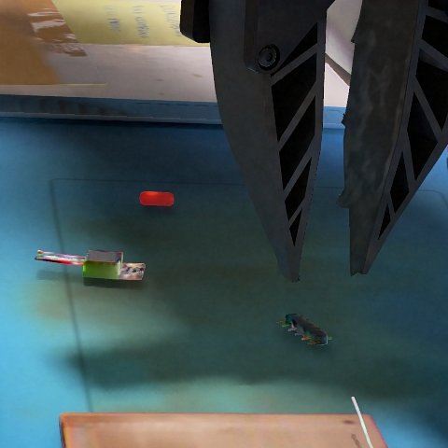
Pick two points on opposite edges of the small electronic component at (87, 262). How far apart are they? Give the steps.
Actual size ≈ 2.9 cm
Opposite edges: (34, 259), (145, 267)
Apparent size = √((145 - 34)² + (267 - 259)²) = 111 px
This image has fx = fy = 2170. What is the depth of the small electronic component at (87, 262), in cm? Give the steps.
Distance = focal length × actual size / apparent size = 2170 × 2.9 / 111 = 56.7 cm
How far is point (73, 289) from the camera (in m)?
0.563
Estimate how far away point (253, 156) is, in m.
0.509
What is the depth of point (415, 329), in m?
0.556
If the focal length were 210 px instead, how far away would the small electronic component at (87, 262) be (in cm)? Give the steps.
Distance = focal length × actual size / apparent size = 210 × 2.9 / 111 = 5.5 cm
